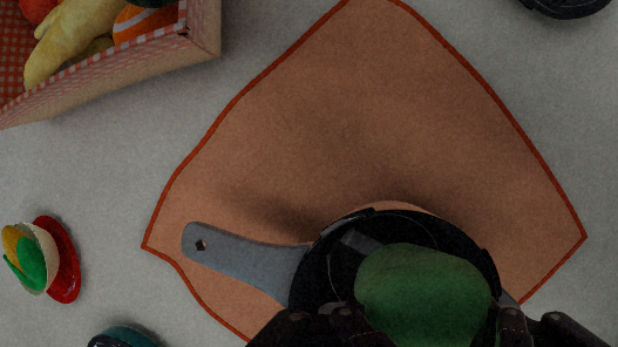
### need to line the fingers up with the toy corn cob @ (28, 271), which way, left or right?
left

### Along the gripper's pointing direction, how far is the fingertip plane from the toy corn cob @ (28, 271) (cm)?
1.9 cm

### What vertical offset, in the gripper frame, lies between the toy corn cob @ (28, 271) and the gripper's approach axis (cm)?
down: 2.1 cm

